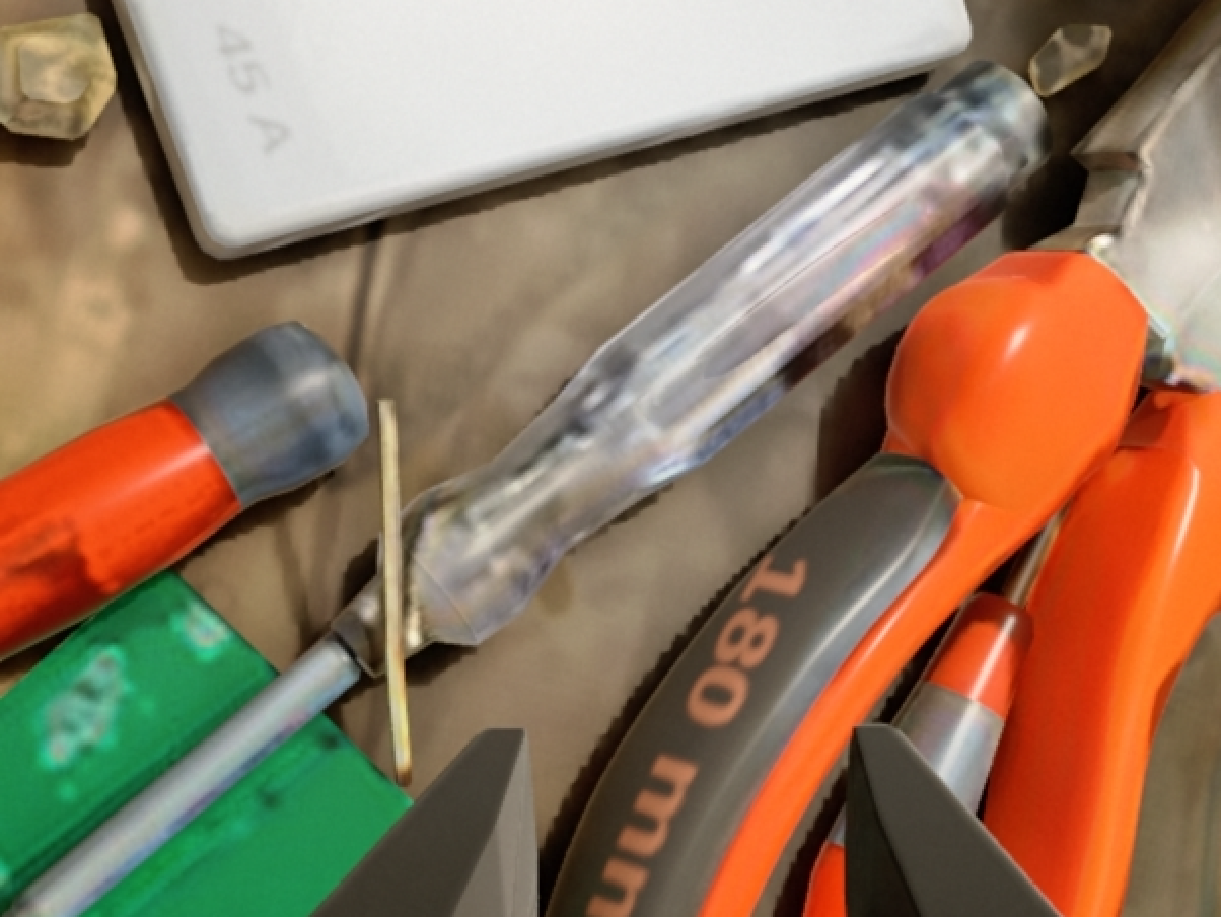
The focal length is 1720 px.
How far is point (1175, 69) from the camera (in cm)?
19.8
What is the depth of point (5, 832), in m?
0.160
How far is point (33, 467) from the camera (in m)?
0.154
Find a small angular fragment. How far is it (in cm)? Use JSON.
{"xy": [1069, 57], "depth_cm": 20.6}
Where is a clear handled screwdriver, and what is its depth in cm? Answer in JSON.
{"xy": [702, 376], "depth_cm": 17.3}
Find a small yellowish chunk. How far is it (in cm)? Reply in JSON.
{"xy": [74, 65], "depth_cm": 15.8}
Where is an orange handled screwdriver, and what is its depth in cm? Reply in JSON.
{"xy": [165, 447], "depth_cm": 15.5}
